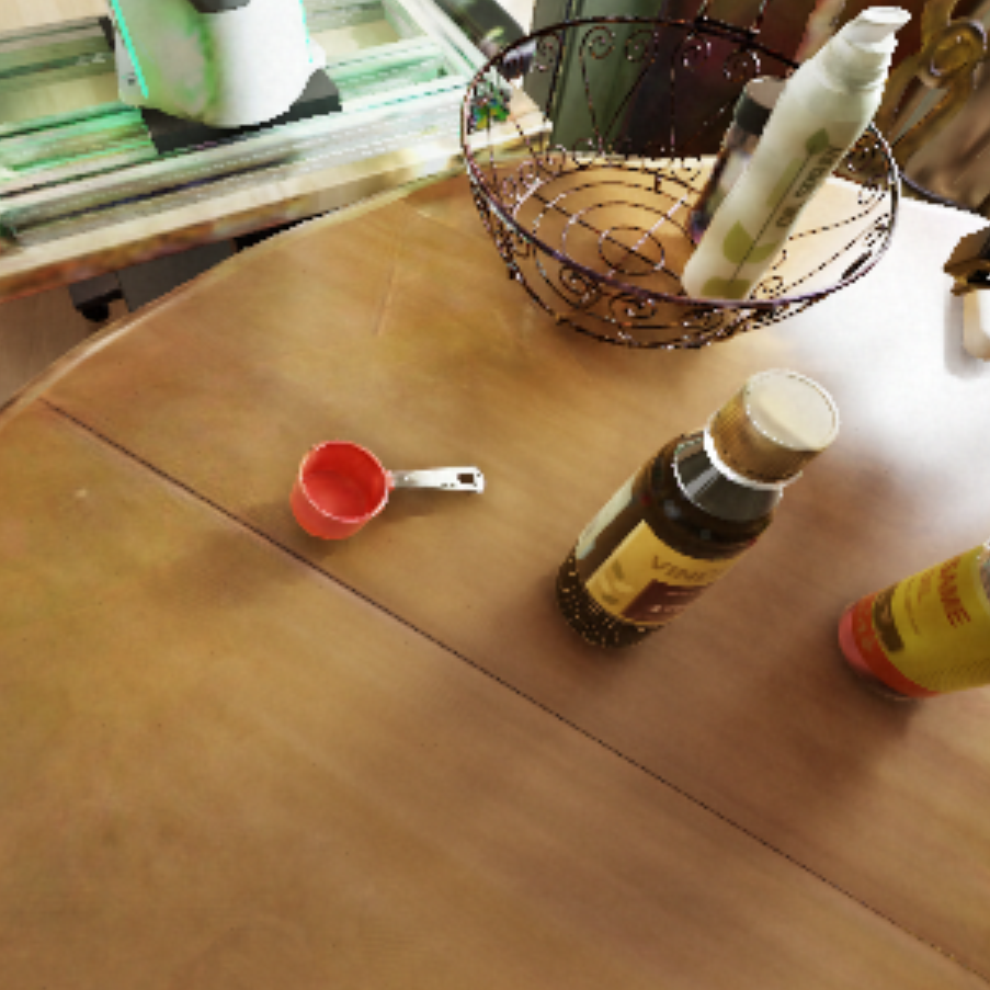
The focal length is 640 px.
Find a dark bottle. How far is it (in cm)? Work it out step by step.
Pixel: (682, 518)
Edges: (621, 490), (719, 580)
Apparent size = √((719 − 621)² + (580 − 490)²) = 133 px
Real size ≈ 5.6 cm
Depth = focal length × real size ÷ apparent size = 640 × 5.6 ÷ 133 = 26.9 cm
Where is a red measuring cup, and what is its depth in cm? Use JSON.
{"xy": [353, 491], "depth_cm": 41.1}
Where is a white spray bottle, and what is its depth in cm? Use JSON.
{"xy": [761, 212], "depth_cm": 42.4}
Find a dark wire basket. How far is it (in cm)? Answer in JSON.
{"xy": [873, 136], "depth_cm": 45.7}
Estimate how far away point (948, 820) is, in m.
0.343
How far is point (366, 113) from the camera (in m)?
0.599
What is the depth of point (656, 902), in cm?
31.6
